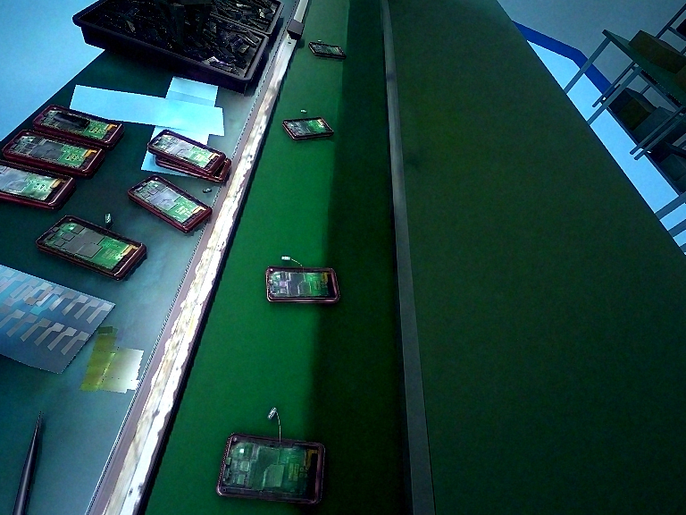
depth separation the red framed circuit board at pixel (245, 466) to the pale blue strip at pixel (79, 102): 235 millimetres
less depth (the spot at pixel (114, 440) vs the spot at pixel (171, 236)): The spot at pixel (114, 440)
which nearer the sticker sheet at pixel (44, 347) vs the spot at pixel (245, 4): The sticker sheet at pixel (44, 347)
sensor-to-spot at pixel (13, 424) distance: 335 millimetres
